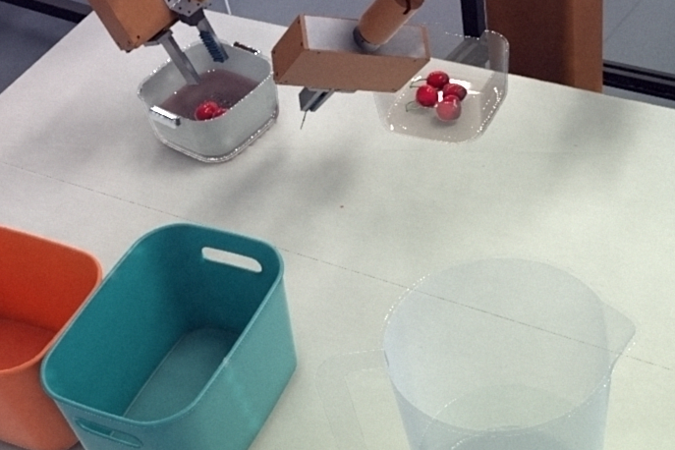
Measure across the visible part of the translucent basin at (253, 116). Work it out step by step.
Physical span ≈ 17.4 cm
Edge pixels: (142, 106), (276, 117)
Span in the image = sqrt((276 - 142)^2 + (117 - 106)^2) = 134 px
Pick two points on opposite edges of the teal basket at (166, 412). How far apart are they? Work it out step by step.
Physical span ≈ 21.9 cm
Edge pixels: (91, 293), (269, 416)
Span in the image = sqrt((269 - 91)^2 + (416 - 293)^2) = 216 px
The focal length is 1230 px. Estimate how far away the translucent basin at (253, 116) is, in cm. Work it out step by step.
Distance from the camera = focal length * physical span / span in the image = 1230 * 17.4 / 134 = 159.7 cm
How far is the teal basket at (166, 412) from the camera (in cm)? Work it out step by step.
Distance from the camera = focal length * physical span / span in the image = 1230 * 21.9 / 216 = 124.7 cm
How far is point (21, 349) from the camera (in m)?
1.407
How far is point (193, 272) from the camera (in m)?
1.328
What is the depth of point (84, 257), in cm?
128.1
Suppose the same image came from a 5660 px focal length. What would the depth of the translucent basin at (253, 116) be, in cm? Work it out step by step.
Distance from the camera = focal length * physical span / span in the image = 5660 * 17.4 / 134 = 735.0 cm
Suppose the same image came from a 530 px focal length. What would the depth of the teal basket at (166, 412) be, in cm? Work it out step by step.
Distance from the camera = focal length * physical span / span in the image = 530 * 21.9 / 216 = 53.7 cm
